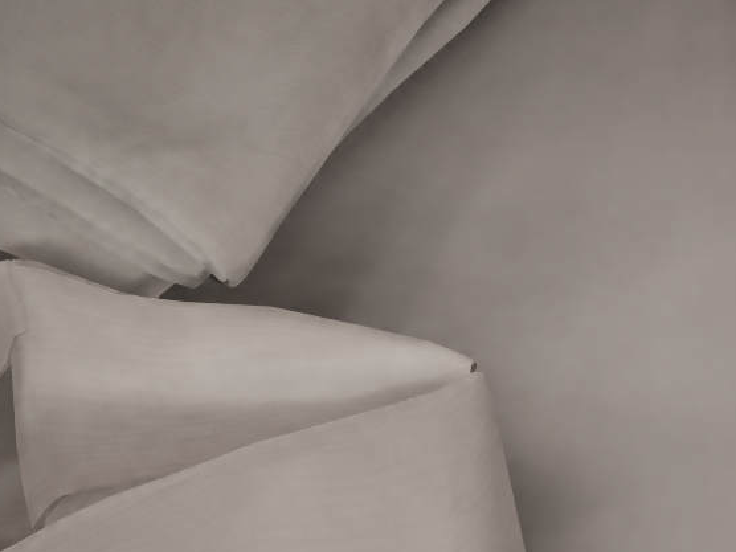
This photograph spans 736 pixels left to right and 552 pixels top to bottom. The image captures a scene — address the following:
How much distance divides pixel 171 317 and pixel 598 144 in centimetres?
13.4

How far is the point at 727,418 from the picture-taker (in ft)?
1.442

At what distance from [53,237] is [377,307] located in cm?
8.4

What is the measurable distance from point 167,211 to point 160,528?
0.105 meters

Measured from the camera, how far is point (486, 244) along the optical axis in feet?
1.513

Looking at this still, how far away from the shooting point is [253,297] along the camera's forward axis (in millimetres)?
459

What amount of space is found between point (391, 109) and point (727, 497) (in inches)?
4.74

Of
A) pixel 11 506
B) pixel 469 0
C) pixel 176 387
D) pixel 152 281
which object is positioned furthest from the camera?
pixel 469 0

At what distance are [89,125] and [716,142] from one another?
0.485 feet

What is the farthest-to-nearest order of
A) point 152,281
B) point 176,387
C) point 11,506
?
point 11,506, point 152,281, point 176,387

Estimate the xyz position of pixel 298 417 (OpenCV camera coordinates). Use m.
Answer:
(-0.013, 0.026, 0.369)

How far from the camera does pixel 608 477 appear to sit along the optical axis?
1.429 ft

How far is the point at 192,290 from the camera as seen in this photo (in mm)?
461

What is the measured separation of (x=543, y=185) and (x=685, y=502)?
81 millimetres

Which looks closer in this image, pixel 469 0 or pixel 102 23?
pixel 102 23

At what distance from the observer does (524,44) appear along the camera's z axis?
483 mm

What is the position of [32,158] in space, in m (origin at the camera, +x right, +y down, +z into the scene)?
(-0.068, -0.024, 0.412)

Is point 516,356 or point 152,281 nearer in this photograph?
point 152,281

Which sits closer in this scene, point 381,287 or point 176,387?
point 176,387

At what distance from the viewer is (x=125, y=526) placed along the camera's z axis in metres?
0.302

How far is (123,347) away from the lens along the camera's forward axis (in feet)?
1.239

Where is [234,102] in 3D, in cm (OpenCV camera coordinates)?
(-2.7, -3.5, 41.6)

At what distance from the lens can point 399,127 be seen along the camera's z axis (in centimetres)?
47.6
